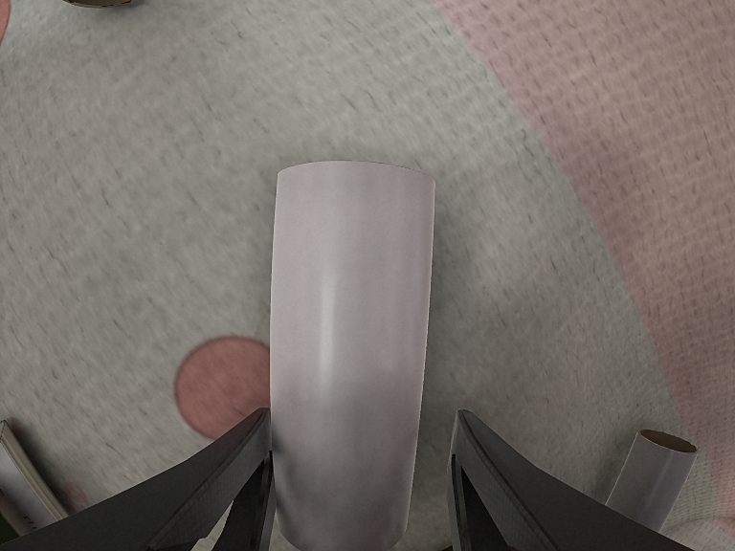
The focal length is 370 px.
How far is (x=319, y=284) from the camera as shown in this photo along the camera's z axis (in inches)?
2.82

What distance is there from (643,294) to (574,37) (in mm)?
124

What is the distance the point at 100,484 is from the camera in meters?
0.096

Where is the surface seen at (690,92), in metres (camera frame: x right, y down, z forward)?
(0.133, -0.075, 0.097)

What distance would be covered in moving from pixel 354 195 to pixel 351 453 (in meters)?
0.054

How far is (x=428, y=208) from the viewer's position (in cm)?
7.9

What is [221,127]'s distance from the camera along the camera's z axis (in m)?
0.097

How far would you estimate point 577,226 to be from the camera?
0.140m

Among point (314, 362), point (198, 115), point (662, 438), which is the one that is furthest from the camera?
point (662, 438)

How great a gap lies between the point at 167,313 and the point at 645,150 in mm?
191

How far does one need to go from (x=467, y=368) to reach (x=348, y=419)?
0.213 feet

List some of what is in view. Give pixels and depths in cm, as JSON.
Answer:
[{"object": "white tube", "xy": [362, 496], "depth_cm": 7.4}]

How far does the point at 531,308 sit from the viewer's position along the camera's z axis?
13.5 centimetres

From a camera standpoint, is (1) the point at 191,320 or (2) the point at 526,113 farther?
(2) the point at 526,113

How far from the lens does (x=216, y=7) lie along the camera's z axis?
0.305ft

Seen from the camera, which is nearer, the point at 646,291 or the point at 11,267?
the point at 11,267

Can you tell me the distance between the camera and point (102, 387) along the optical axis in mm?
95

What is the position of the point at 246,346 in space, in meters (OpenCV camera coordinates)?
(-0.036, 0.021, 0.104)
